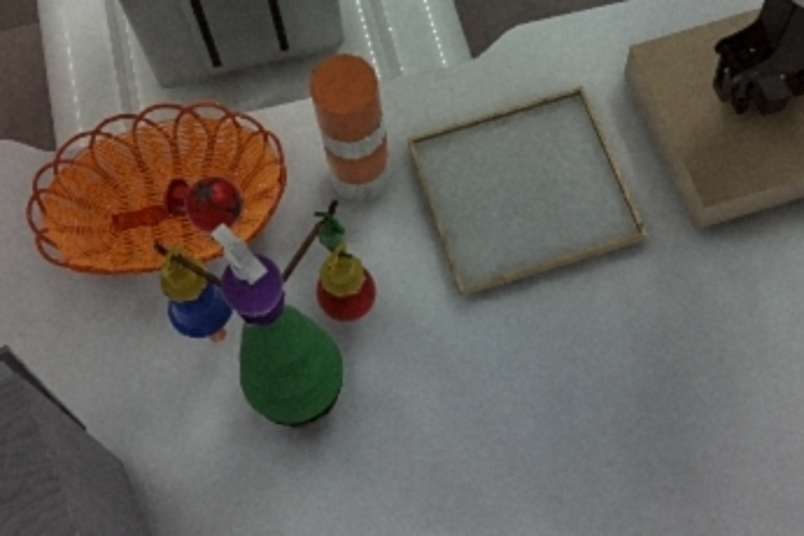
Planning a pinch grasp on the shallow square tray at pixel 541,199: how wide is it?
(A) 13.3 centimeters
(B) 6.8 centimeters
=> A
What's nearer the camera in this picture, the tree at pixel 278,364 or the container at pixel 355,175?
(A) the container
(B) the tree
=> B
What's the orange lid at pixel 339,85's width?
(A) 7.7 centimeters
(B) 2.2 centimeters
(C) 4.1 centimeters
=> C
